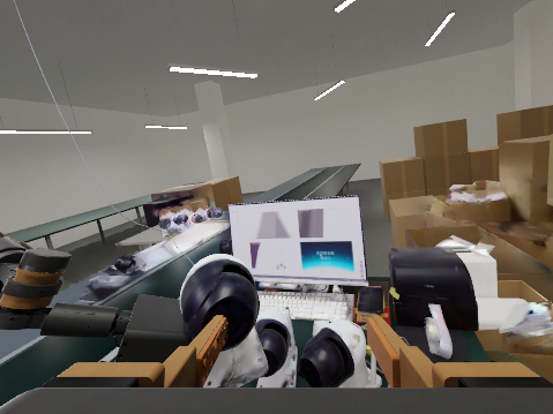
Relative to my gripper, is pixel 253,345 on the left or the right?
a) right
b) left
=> b
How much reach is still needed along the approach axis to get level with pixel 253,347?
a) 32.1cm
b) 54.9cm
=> a
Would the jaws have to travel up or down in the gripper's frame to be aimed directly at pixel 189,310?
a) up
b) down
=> b
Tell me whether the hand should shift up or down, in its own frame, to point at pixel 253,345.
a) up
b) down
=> b
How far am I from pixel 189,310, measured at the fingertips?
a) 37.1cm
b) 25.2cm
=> b
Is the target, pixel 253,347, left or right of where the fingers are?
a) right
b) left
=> b
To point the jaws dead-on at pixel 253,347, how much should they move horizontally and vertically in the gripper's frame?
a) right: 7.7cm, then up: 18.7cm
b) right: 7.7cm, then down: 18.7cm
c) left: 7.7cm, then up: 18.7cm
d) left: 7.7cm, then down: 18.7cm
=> d
